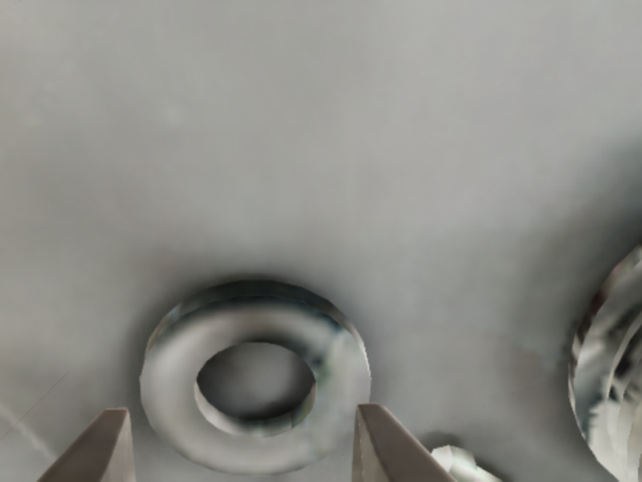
[request] The grey spacer washer: how wide?
A. 0.8 centimetres
B. 3.1 centimetres
C. 0.4 centimetres
D. 1.6 centimetres
[reply] B.
[request] What is the depth value of the grey spacer washer?
A. 7.3 centimetres
B. 12.7 centimetres
[reply] B.
